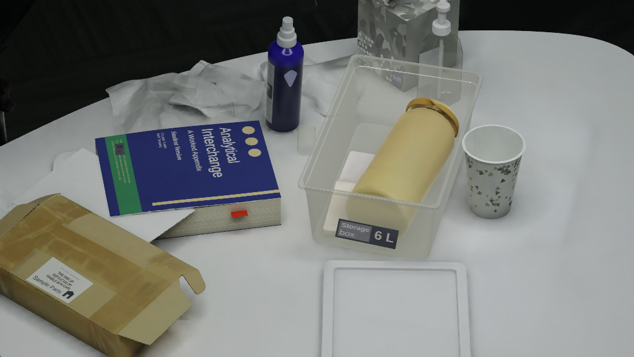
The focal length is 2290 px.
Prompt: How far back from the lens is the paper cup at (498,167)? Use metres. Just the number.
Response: 3.13

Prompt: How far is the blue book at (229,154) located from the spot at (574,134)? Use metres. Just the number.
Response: 0.52

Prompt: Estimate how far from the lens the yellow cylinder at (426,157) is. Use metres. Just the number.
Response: 3.18

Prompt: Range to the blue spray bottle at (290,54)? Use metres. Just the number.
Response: 3.26

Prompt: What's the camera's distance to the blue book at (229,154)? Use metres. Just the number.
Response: 3.23

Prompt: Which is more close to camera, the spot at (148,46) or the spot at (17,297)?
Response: spot at (17,297)

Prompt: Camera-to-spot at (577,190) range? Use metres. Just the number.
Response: 3.25

